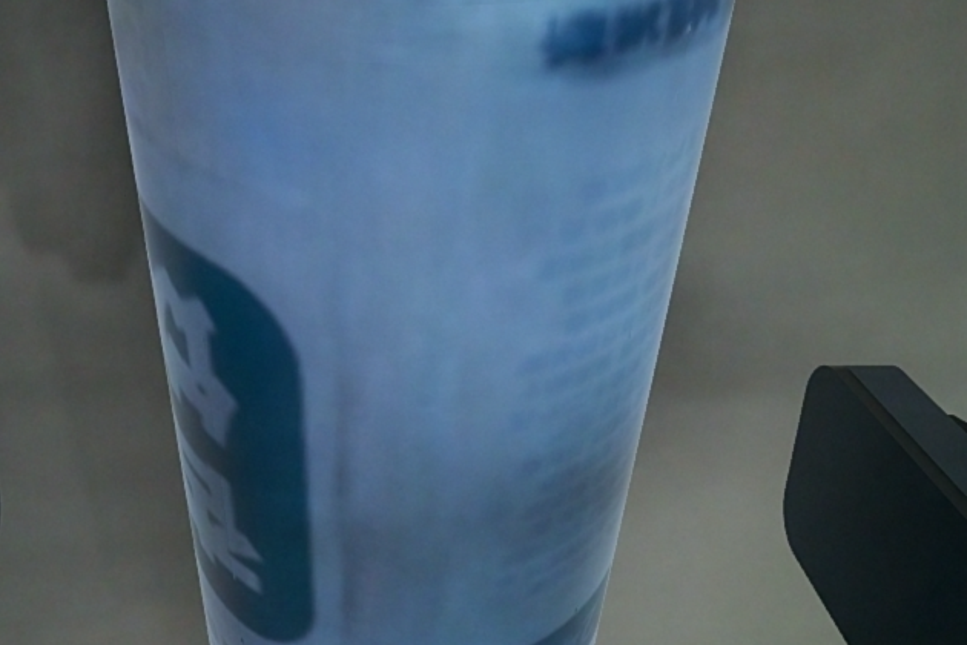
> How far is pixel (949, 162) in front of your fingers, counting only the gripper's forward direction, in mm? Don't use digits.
twenty-seven millimetres
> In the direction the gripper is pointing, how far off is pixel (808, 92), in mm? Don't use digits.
twenty-five millimetres
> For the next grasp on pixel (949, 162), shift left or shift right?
right
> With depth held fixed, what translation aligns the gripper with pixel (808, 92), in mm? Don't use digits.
right fifty millimetres and up thirty millimetres
